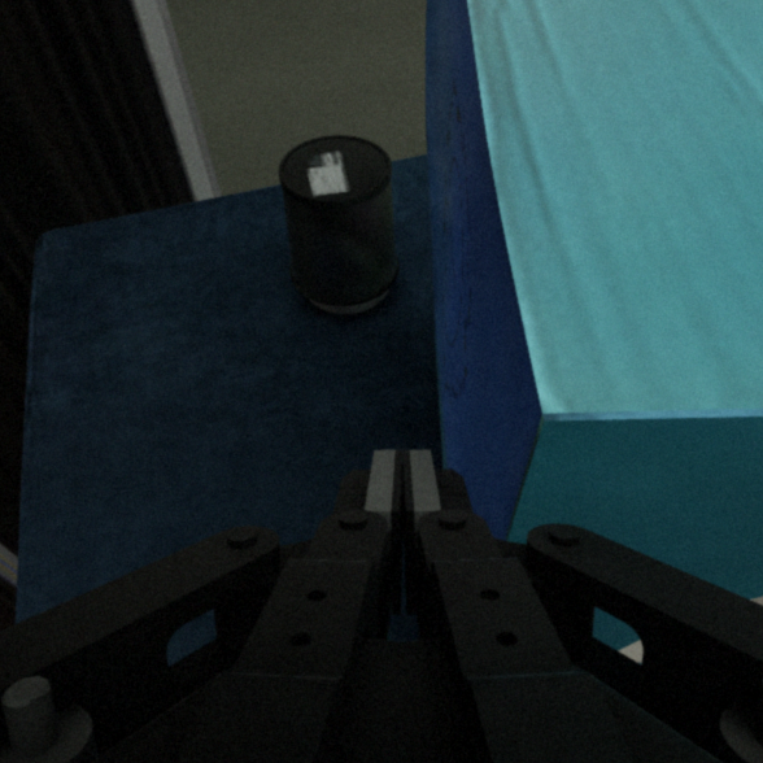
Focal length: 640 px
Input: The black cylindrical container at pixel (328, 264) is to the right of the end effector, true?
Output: no
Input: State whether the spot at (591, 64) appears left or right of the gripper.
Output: right
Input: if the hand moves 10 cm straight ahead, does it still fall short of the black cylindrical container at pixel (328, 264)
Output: yes
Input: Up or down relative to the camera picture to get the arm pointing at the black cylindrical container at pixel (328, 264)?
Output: up
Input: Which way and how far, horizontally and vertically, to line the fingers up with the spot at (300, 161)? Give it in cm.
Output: left 7.3 cm, up 10.4 cm
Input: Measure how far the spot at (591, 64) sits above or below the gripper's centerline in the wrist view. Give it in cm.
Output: up 9.9 cm
